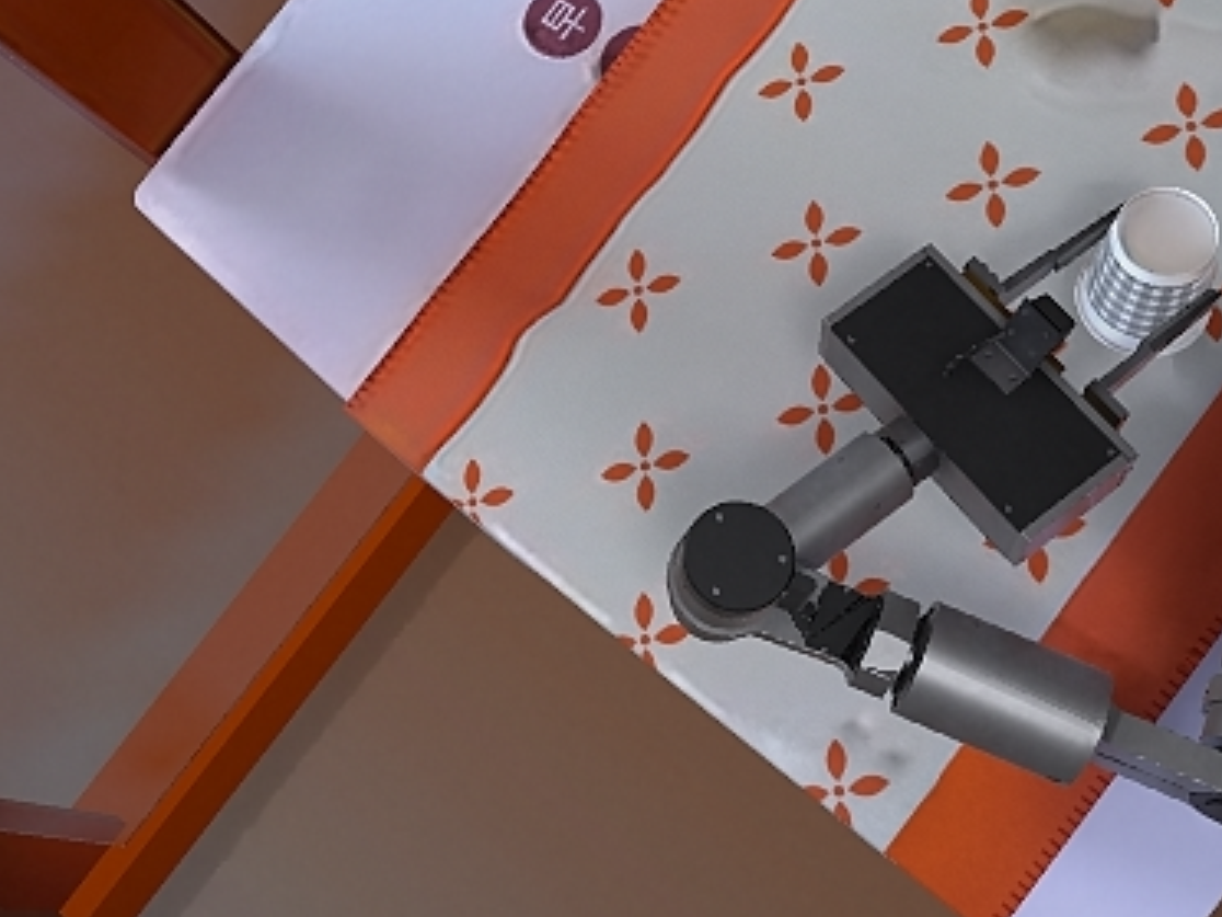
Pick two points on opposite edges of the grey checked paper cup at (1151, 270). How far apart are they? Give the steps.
Actual size ≈ 5.7 cm
Edges: (1104, 240), (1194, 298)
Size in the image = √((1194 − 1104)² + (298 − 240)²) = 107 px
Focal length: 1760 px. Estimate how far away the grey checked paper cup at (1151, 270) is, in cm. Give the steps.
Depth = focal length × actual size ÷ size in the image = 1760 × 5.7 ÷ 107 = 93.8 cm
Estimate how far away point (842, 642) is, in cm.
85.9
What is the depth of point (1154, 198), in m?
0.949
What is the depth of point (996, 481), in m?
0.901
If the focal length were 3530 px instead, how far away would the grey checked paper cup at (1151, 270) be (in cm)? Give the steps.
Depth = focal length × actual size ÷ size in the image = 3530 × 5.7 ÷ 107 = 188.0 cm
